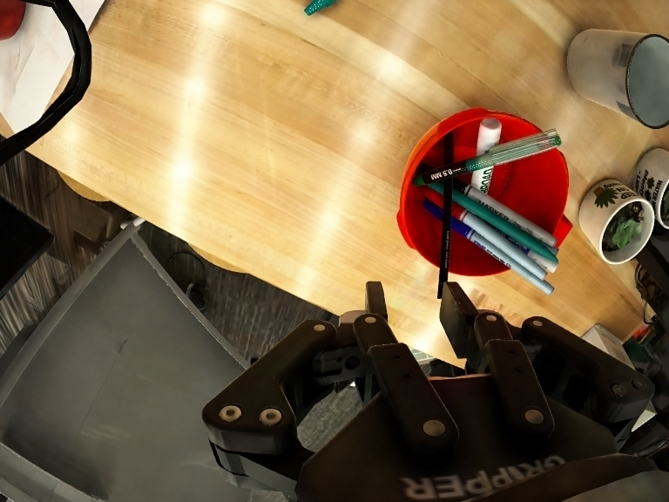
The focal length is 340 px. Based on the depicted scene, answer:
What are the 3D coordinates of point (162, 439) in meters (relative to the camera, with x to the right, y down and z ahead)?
(-0.660, 0.724, 1.045)

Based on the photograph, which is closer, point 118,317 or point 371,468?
point 371,468

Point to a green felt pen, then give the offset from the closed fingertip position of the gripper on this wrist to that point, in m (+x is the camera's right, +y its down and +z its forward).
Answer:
(488,214), offset (0.087, -0.052, 0.090)

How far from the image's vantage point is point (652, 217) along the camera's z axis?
0.805ft

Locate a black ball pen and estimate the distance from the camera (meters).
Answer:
(446, 251), 0.261 meters

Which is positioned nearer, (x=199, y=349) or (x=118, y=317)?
(x=118, y=317)

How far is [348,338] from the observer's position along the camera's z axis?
0.118m

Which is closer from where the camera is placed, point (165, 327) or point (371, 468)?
point (371, 468)

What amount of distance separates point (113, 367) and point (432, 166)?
1.230m

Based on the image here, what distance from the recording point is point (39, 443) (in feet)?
2.006

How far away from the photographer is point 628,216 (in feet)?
0.874

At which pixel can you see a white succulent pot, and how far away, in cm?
[618,239], 27.1 cm

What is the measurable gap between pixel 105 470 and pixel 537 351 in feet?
4.154

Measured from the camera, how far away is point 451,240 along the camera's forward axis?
0.303 metres

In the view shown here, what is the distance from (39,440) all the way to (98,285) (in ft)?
2.005

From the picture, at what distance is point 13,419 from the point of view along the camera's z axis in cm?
56.7

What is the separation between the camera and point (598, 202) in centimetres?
27.4

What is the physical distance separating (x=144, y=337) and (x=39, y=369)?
0.478 m

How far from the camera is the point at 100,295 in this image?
41.07 inches

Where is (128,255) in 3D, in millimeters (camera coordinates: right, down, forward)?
(-855, 20, 1228)
